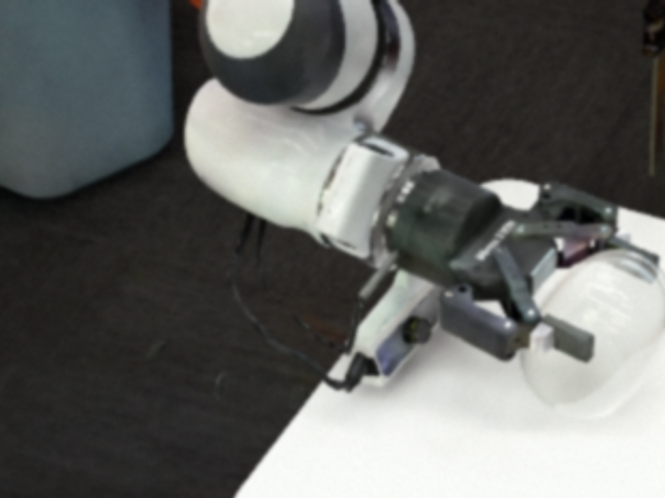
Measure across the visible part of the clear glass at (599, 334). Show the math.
Physical size ≈ 8.6 cm
Edge pixels: (553, 288), (644, 379)
Apparent size = √((644 - 553)² + (379 - 288)²) = 129 px
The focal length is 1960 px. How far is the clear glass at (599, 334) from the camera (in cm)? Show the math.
Distance = focal length × physical size / apparent size = 1960 × 8.6 / 129 = 130.7 cm
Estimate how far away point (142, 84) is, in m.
2.566
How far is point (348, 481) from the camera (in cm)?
132.8
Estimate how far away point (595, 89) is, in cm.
271.9
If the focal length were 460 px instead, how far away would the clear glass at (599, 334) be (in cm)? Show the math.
Distance = focal length × physical size / apparent size = 460 × 8.6 / 129 = 30.7 cm
